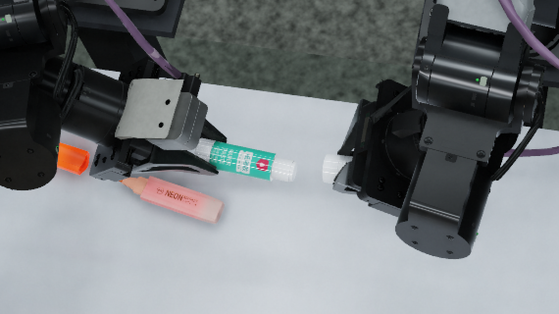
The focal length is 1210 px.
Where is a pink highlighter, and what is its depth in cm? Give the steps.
Position in the image: (163, 190)
Endpoints: (166, 208), (174, 184)
Size in the image = sqrt((174 - 166)^2 + (208 - 184)^2) = 25 px
Actual size ≈ 2.5 cm
Depth = focal length * actual size / size in the image = 1210 * 2.5 / 25 = 121.0 cm
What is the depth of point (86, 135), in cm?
101.9
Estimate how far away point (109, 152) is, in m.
1.03
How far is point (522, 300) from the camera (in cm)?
109.2
